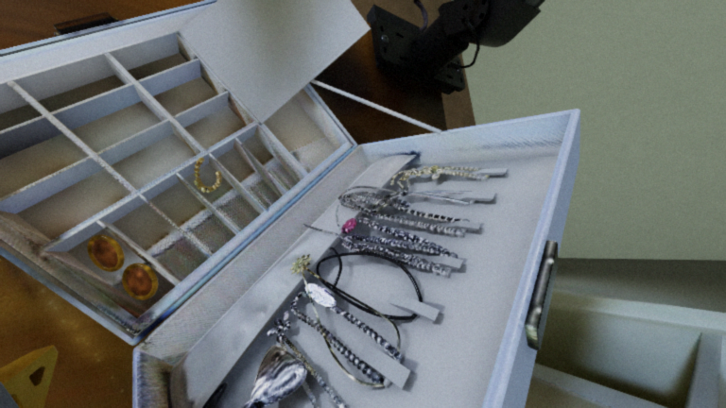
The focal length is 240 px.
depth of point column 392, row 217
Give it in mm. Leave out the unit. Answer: 154
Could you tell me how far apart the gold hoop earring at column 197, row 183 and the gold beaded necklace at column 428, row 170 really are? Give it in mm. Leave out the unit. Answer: 177
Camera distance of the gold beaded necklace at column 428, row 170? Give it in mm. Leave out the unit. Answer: 179
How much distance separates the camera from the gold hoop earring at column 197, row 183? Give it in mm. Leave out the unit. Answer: 181
